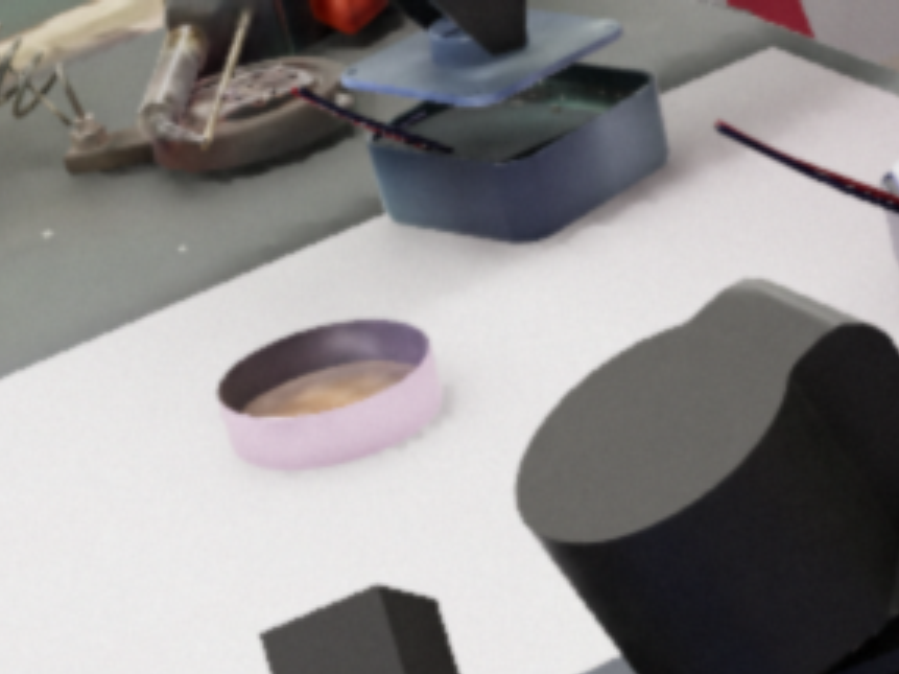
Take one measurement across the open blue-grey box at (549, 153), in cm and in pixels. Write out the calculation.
Real span ≈ 8.8 cm
Edges: (373, 167), (670, 144)
Span in pixels = √((670 − 373)² + (167 − 144)²) = 298 px
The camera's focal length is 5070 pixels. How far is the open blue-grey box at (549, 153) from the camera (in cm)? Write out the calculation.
Depth = focal length × real span / span in pixels = 5070 × 8.8 / 298 = 149.7 cm
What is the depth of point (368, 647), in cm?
90.6
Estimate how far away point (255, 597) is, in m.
1.313
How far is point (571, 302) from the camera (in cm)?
143.7
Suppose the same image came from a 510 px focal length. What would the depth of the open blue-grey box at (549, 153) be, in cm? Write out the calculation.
Depth = focal length × real span / span in pixels = 510 × 8.8 / 298 = 15.1 cm
